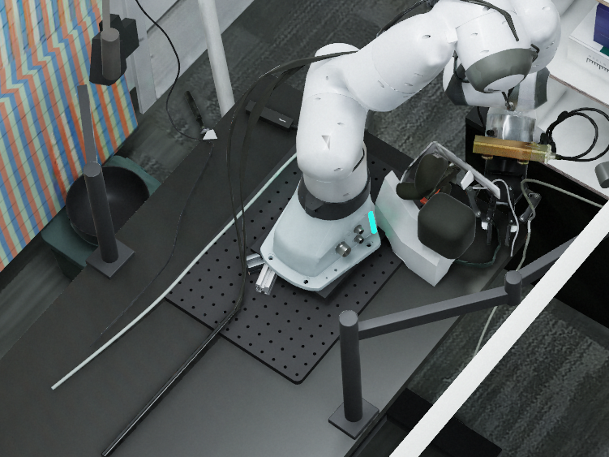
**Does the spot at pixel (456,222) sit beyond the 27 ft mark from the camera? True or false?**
False

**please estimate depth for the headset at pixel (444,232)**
14.5 ft

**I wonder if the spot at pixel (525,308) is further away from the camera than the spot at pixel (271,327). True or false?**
False

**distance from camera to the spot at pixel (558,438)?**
17.6 ft

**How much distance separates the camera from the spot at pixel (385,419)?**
17.4 ft

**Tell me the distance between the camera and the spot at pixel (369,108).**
13.7 ft

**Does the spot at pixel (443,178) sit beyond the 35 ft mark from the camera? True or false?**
False

